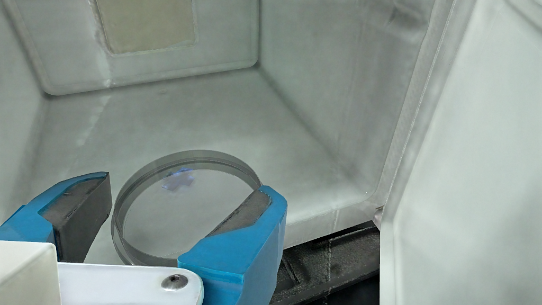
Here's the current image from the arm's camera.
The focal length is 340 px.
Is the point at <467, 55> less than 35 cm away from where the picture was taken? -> Yes
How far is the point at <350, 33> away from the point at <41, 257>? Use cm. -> 24.8 cm
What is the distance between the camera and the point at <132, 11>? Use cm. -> 36.8 cm
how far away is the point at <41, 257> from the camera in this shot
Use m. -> 0.062 m
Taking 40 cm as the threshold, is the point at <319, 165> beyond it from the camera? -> No
